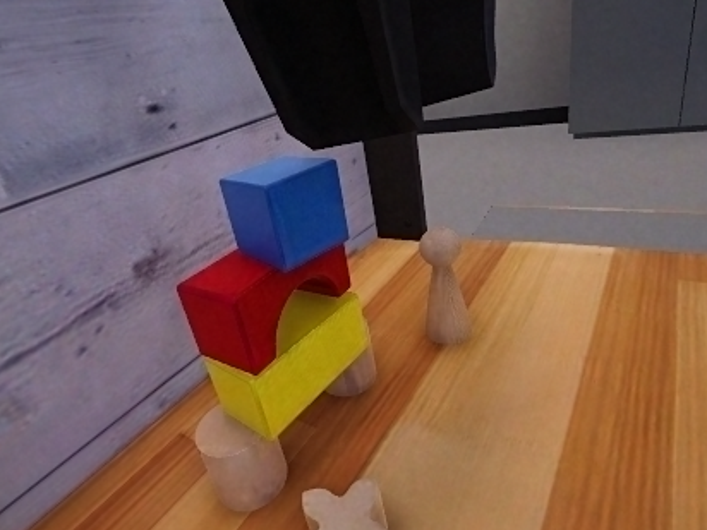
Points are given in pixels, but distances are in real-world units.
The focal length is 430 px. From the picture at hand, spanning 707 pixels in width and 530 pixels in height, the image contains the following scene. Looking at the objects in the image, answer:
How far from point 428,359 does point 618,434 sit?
0.081m

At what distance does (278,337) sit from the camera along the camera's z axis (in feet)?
0.518

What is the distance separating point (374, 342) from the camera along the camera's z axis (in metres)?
0.243

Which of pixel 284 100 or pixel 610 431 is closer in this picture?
pixel 284 100

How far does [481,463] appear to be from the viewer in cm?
16.8

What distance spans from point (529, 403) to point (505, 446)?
0.025 meters

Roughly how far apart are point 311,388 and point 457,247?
0.097 metres

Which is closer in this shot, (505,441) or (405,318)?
(505,441)

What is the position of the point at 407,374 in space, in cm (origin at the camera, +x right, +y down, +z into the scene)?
(2.5, 5.3, 21.6)

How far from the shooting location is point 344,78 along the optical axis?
7.7 centimetres

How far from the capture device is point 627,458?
0.163m

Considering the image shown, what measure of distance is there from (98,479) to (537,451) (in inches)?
7.23

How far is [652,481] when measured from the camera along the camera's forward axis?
155 mm

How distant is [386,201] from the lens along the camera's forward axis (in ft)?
1.138

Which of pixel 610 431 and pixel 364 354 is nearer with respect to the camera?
pixel 610 431

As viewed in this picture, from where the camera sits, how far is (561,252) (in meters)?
0.297

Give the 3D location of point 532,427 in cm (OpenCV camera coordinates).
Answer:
(6.9, 6.3, 17.9)
